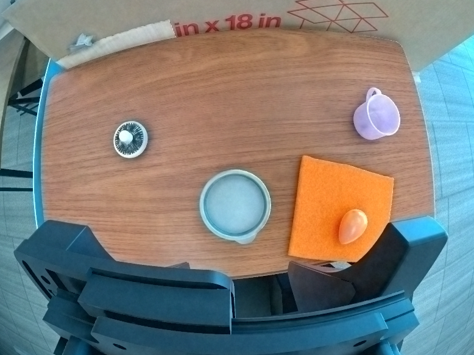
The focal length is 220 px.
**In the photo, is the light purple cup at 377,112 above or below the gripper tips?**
above

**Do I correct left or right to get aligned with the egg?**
right

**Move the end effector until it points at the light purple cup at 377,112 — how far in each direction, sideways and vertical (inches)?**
8 right, 4 up

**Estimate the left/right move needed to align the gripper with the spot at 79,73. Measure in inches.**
10 left

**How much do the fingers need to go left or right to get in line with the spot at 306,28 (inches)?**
4 right

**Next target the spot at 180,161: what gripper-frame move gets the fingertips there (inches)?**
3 left, 1 up, 5 forward

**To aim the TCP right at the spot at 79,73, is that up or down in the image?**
up

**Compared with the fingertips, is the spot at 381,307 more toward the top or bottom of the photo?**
bottom

